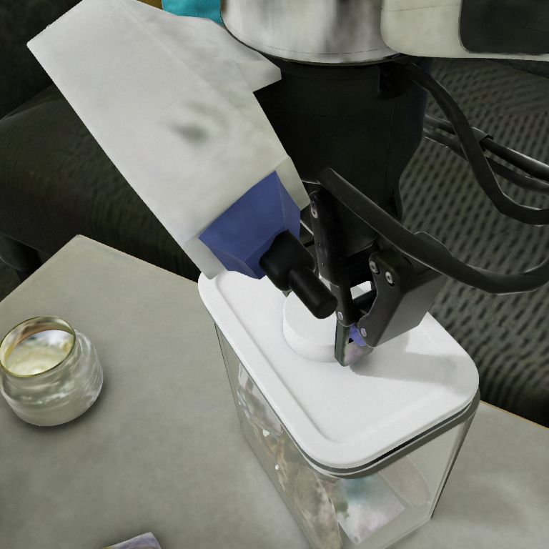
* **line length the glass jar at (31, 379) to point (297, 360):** 24 cm.
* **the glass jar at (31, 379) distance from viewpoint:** 49 cm.
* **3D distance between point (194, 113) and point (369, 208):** 6 cm.
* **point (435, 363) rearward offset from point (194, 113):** 16 cm.
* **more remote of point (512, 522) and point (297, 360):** Point (512, 522).
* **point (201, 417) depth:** 53 cm.
